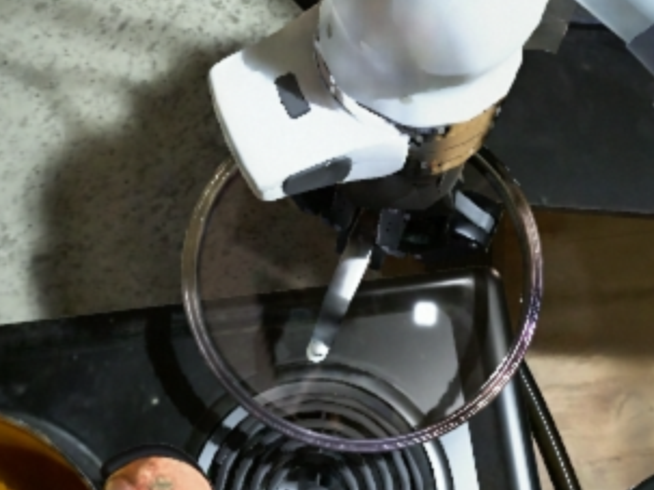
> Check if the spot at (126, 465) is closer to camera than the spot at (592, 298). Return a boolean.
True
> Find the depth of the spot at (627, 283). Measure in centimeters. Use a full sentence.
The estimated depth of the spot at (627, 283) from the camera is 177.5 centimetres.
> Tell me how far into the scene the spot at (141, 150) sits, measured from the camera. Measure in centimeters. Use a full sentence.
Along the camera's viewing axis, the spot at (141, 150) is 89.6 centimetres out.
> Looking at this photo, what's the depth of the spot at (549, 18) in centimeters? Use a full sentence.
The distance between the lens and the spot at (549, 18) is 55.6 centimetres.
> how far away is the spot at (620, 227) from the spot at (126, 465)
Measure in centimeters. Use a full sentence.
The straight-line distance between the spot at (126, 465) and the spot at (620, 227) is 129.9 centimetres.
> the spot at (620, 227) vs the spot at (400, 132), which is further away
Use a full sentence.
Measured from the camera, the farther of the spot at (620, 227) and the spot at (400, 132) is the spot at (620, 227).
